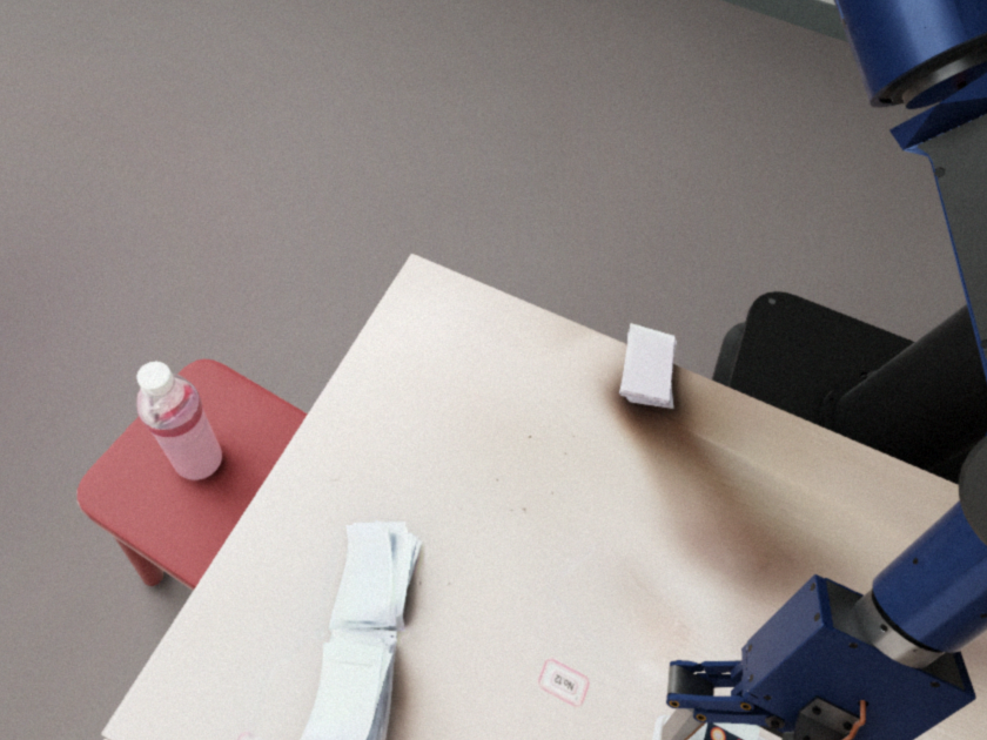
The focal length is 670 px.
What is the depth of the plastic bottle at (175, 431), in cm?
75.7
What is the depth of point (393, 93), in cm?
197.7
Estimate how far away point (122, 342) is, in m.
1.510
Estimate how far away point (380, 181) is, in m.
1.803
